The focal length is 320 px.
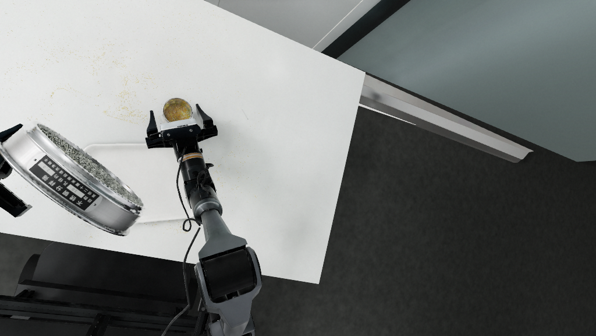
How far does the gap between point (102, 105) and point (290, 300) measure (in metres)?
1.35

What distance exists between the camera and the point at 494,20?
1.32 m

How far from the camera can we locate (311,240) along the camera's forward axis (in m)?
0.96

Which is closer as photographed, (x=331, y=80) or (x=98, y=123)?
(x=98, y=123)

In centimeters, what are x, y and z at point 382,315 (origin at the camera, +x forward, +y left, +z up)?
(193.1, -51.1, -88.6)

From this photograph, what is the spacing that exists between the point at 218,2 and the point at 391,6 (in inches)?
33.02

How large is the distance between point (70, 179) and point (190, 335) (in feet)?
2.02

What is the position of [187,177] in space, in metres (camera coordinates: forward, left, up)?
(0.706, 0.243, -0.021)

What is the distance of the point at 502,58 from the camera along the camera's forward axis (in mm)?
1554

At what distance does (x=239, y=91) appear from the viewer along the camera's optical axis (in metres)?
0.90

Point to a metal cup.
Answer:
(183, 102)

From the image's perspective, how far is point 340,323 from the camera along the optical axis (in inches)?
71.72

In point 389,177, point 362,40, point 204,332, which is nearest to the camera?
point 204,332

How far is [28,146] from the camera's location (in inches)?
15.40

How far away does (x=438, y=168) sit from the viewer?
7.067ft

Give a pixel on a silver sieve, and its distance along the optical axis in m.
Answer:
[95, 201], 0.408 m

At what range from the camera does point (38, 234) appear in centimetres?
71.6

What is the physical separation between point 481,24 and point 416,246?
4.288ft

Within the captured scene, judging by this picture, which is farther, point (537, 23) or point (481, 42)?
point (481, 42)
